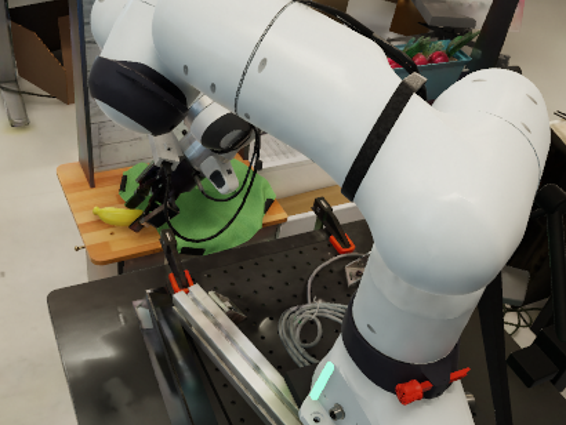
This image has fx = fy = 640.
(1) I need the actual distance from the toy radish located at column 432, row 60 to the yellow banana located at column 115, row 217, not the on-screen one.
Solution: 88.1 cm
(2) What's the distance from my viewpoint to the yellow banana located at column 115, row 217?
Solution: 118.8 cm
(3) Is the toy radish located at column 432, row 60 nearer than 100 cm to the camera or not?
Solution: no
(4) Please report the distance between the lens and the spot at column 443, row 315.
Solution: 57.5 cm
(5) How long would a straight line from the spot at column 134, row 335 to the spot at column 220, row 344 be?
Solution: 12.9 cm
